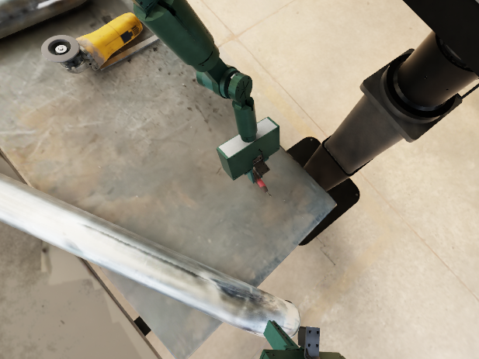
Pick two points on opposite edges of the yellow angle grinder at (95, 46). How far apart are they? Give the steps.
True size ≈ 27.4 cm
Edges: (50, 61), (140, 32)
Size in the image = sqrt((140 - 50)^2 + (61 - 32)^2) = 95 px
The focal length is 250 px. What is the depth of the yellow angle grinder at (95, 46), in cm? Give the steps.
Distance = focal length * true size / size in the image = 250 * 27.4 / 95 = 72.1 cm
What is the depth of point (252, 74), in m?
1.925
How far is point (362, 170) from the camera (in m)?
1.821
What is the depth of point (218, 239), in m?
0.707
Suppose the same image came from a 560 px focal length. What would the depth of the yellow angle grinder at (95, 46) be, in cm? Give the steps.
Distance = focal length * true size / size in the image = 560 * 27.4 / 95 = 161.5 cm
